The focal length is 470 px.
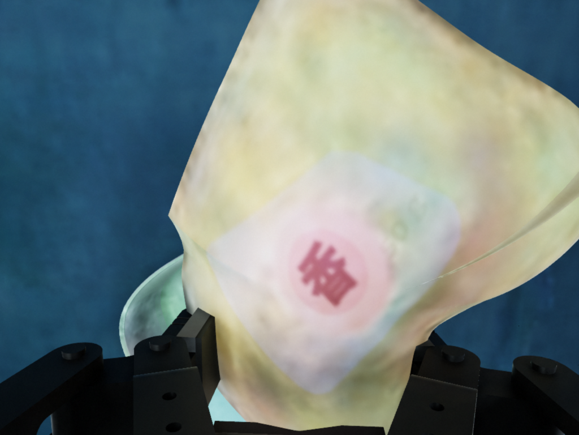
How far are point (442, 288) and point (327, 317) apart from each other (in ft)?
0.088

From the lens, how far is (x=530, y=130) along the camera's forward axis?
114mm

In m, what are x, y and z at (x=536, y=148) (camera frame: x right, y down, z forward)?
(0.059, -0.017, 0.113)

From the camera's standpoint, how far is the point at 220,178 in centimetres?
12.5

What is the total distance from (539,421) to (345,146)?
72 millimetres

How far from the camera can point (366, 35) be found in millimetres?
112

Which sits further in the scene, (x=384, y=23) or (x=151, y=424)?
(x=384, y=23)

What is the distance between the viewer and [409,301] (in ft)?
0.348

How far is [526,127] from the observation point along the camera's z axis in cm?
11.4

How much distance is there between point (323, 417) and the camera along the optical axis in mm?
121

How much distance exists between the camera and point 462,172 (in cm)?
10.7

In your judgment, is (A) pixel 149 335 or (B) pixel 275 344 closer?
(B) pixel 275 344

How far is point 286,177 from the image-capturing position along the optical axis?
11.1 cm

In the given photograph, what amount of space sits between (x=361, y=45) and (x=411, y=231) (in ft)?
0.149

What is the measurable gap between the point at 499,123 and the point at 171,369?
9.4 centimetres

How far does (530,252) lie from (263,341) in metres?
0.067

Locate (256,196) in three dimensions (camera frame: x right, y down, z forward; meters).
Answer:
(-0.008, -0.005, 0.116)

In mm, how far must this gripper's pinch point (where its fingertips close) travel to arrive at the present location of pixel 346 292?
50

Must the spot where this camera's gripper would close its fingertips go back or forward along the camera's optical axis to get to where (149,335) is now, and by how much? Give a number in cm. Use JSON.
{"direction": "forward", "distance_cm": 9.7}

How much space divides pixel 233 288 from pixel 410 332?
0.151 ft

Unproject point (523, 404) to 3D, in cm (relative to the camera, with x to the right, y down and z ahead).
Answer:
(5.0, 4.0, 10.0)

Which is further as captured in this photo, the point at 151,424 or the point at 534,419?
the point at 534,419

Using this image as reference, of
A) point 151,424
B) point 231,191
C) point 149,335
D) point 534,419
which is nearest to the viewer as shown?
point 151,424

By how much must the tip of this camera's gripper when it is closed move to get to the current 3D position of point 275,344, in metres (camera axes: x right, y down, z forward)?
(-0.008, -0.003, -0.035)

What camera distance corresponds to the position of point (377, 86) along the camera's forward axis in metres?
0.108

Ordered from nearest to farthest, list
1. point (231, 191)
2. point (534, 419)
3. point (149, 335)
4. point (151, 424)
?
point (151, 424)
point (534, 419)
point (231, 191)
point (149, 335)

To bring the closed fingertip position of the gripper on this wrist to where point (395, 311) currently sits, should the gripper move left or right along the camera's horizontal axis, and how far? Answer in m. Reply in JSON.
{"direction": "right", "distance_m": 0.020}
